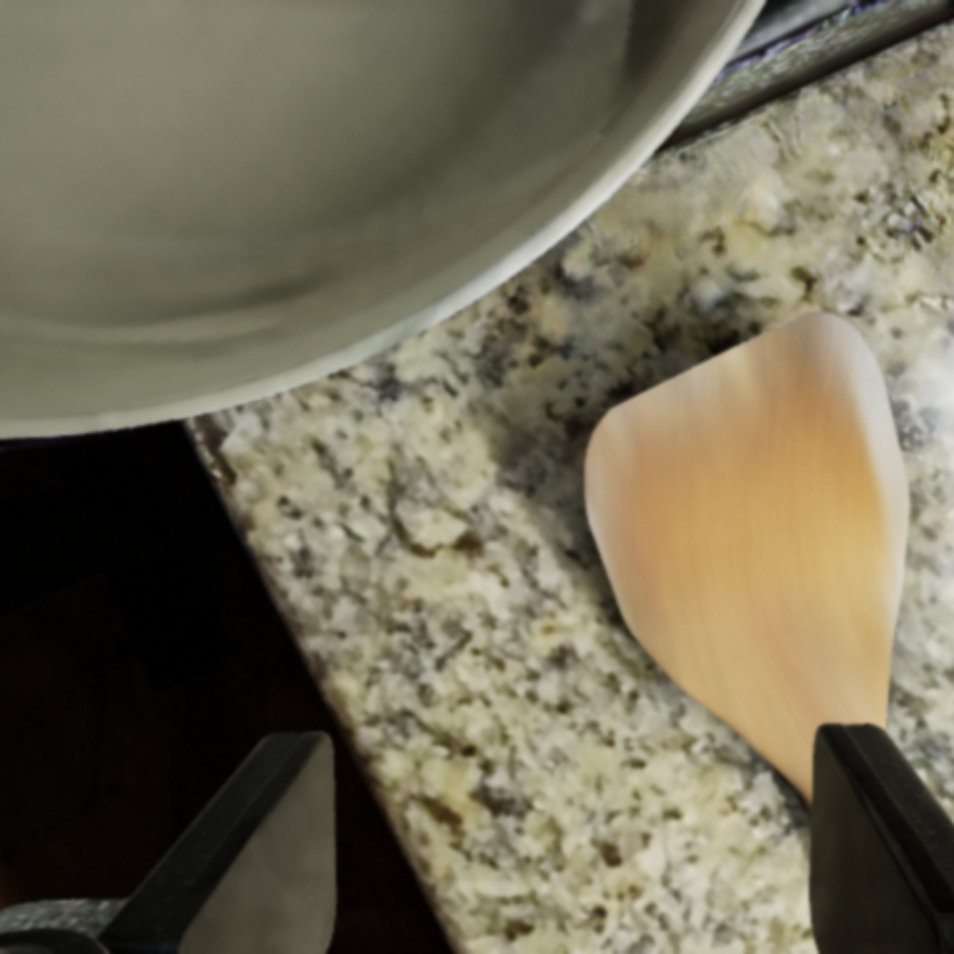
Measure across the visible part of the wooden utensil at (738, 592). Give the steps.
True size ~ 8.2 cm
Edge pixels: (638, 641), (907, 513)
Size in the image = sqrt((907 - 638)**2 + (641 - 513)**2) = 298 px
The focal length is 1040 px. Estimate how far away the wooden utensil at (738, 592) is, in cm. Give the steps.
Distance = focal length * true size / size in the image = 1040 * 8.2 / 298 = 28.6 cm
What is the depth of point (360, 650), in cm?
29.3
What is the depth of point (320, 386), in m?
0.286
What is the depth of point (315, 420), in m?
0.287
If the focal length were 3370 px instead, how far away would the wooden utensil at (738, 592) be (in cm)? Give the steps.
Distance = focal length * true size / size in the image = 3370 * 8.2 / 298 = 92.7 cm
